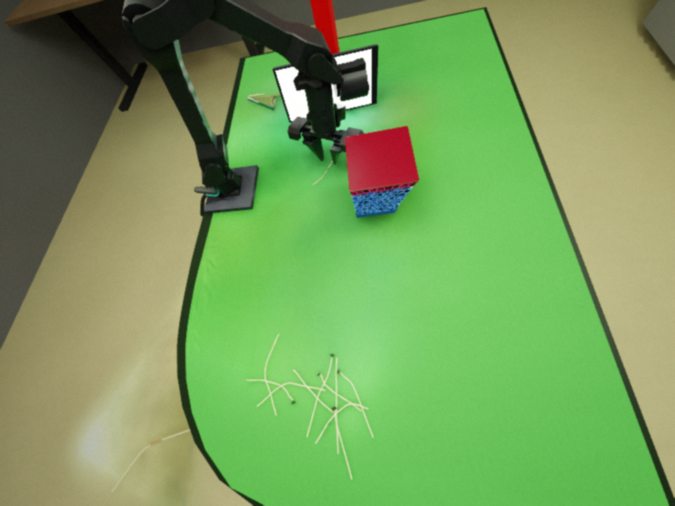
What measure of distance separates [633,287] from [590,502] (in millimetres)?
1202

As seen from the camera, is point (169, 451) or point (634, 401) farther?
point (169, 451)

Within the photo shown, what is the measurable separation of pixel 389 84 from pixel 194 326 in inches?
34.20

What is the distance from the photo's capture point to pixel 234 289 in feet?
1.961

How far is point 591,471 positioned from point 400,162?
580 millimetres

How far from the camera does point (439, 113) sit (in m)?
0.682

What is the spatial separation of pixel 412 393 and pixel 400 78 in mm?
855

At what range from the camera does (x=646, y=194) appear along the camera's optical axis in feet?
4.012

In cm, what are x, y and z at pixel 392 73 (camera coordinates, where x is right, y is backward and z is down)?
(17.2, -77.3, -56.4)

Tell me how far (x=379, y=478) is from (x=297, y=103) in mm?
873

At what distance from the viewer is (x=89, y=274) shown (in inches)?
65.70

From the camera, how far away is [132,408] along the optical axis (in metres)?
1.288

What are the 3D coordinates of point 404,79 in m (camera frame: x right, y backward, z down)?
(0.206, -0.754, -0.531)

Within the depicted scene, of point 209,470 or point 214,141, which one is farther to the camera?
point 209,470

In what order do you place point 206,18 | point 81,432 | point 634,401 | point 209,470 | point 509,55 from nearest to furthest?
point 206,18 < point 634,401 < point 209,470 < point 81,432 < point 509,55

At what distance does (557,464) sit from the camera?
1.270 feet

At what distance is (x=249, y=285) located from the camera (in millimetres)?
594

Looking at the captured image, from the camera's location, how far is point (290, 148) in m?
0.733

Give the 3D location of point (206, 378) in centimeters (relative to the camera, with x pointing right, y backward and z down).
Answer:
(-28.4, -53.2, 27.1)

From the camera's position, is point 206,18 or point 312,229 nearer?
point 206,18

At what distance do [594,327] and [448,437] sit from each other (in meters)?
0.328

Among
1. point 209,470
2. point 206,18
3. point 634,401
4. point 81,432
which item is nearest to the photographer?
point 206,18

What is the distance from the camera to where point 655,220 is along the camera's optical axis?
117.4cm
